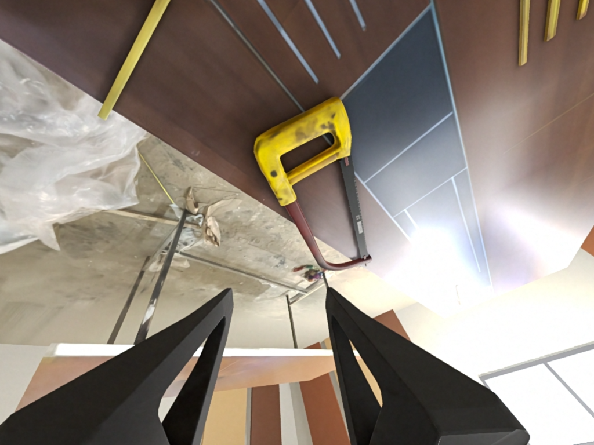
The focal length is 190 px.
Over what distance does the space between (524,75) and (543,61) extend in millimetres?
23

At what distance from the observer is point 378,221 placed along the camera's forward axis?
0.448 m

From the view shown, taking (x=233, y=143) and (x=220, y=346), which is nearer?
(x=220, y=346)

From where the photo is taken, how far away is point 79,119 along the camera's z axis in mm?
756

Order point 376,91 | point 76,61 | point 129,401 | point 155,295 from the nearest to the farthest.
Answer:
point 129,401 < point 76,61 < point 376,91 < point 155,295

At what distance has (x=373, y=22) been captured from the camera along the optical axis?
210 millimetres

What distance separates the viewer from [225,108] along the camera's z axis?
9.25 inches

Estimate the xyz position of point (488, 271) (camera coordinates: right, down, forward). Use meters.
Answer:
(0.841, 0.216, 0.846)

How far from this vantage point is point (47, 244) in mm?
1067

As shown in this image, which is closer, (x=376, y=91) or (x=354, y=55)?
(x=354, y=55)

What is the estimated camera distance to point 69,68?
0.187 meters

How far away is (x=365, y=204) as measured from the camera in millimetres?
400

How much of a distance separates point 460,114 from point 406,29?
6.57 inches

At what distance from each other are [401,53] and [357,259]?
434mm

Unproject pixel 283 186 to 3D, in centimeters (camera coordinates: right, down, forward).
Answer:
(-2.1, -5.6, 30.1)

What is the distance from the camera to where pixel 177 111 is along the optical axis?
22.7 centimetres

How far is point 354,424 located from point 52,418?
0.087m
